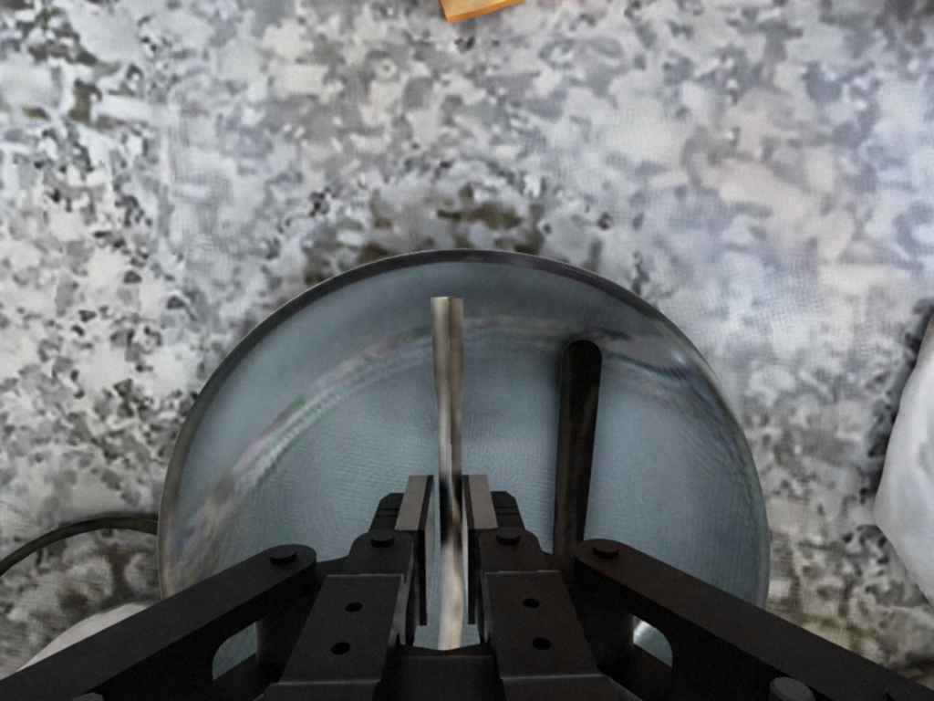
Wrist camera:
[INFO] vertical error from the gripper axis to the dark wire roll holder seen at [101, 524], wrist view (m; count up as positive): -0.028
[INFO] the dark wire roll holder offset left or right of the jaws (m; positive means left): 0.131
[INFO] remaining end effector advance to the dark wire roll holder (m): 0.060
